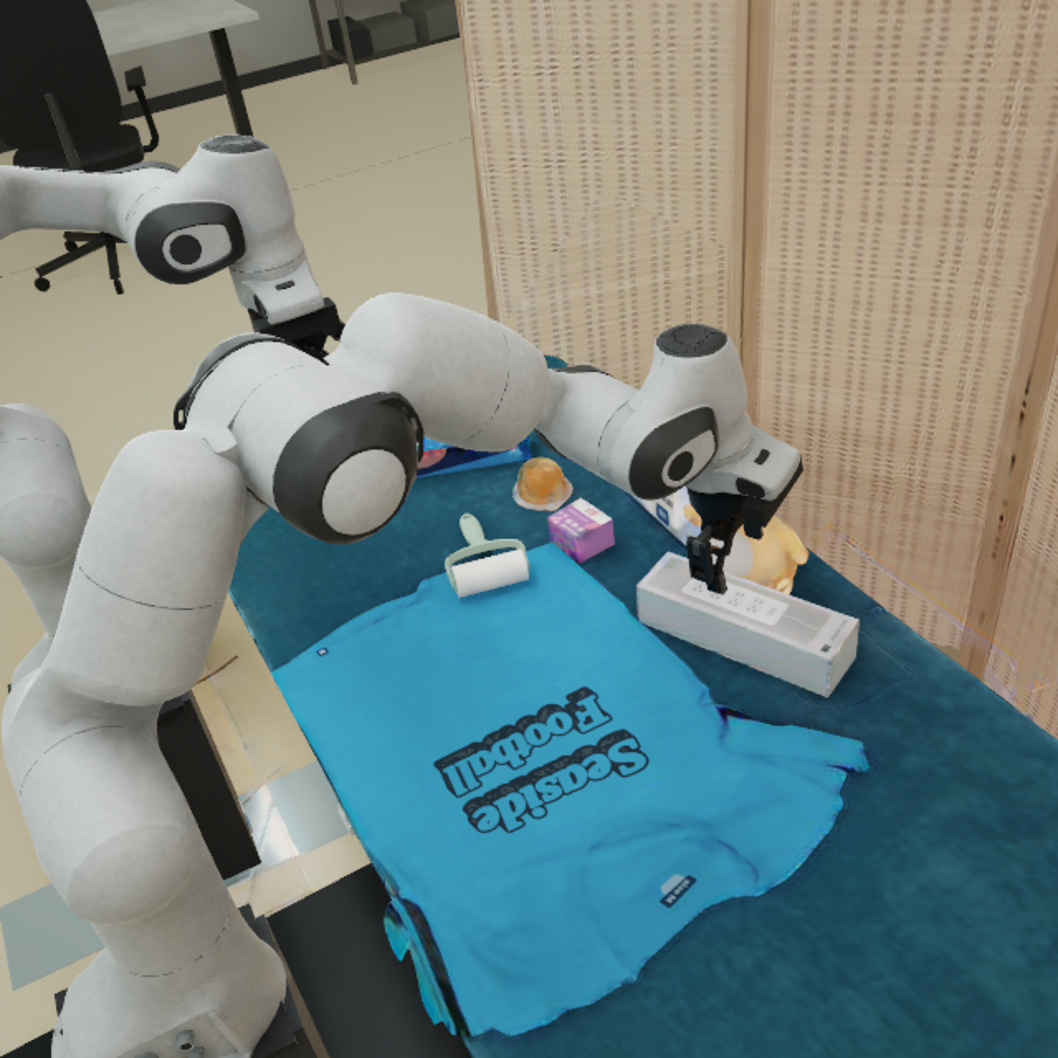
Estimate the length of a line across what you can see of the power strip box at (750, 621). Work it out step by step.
Actual size ~ 27.4 cm
Opposite edges: (643, 578), (852, 662)
Size in pixels = sqrt((852 - 643)**2 + (662 - 578)**2) = 225 px
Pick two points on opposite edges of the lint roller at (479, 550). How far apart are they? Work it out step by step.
Actual size ~ 10.6 cm
Opposite edges: (446, 559), (520, 541)
Size in pixels = sqrt((520 - 446)**2 + (559 - 541)**2) = 76 px
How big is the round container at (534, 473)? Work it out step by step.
Actual size ~ 8.5 cm
Opposite edges: (515, 484), (570, 484)
Size in pixels = 570 - 515 = 55 px
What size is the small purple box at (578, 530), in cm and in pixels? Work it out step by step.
Actual size ~ 8.6 cm
Opposite edges: (555, 544), (607, 515)
Size in pixels = sqrt((607 - 555)**2 + (544 - 515)**2) = 60 px
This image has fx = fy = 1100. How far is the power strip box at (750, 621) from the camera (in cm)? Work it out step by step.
Distance from the camera = focal length * actual size / size in pixels = 1100 * 27.4 / 225 = 134.0 cm
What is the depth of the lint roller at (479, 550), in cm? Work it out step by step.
Distance from the camera = focal length * actual size / size in pixels = 1100 * 10.6 / 76 = 153.4 cm
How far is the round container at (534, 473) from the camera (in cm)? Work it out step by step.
Distance from the camera = focal length * actual size / size in pixels = 1100 * 8.5 / 55 = 170.0 cm
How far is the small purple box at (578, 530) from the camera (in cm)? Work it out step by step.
Distance from the camera = focal length * actual size / size in pixels = 1100 * 8.6 / 60 = 157.7 cm
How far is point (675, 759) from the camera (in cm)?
124.8
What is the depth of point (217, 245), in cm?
115.5
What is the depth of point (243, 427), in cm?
79.0
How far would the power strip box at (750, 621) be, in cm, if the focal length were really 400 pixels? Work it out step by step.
Distance from the camera = focal length * actual size / size in pixels = 400 * 27.4 / 225 = 48.7 cm
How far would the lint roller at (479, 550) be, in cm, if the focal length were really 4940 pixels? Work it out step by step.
Distance from the camera = focal length * actual size / size in pixels = 4940 * 10.6 / 76 = 689.0 cm
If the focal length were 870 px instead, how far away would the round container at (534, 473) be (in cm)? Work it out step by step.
Distance from the camera = focal length * actual size / size in pixels = 870 * 8.5 / 55 = 134.5 cm
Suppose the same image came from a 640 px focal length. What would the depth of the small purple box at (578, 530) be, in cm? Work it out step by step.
Distance from the camera = focal length * actual size / size in pixels = 640 * 8.6 / 60 = 91.7 cm
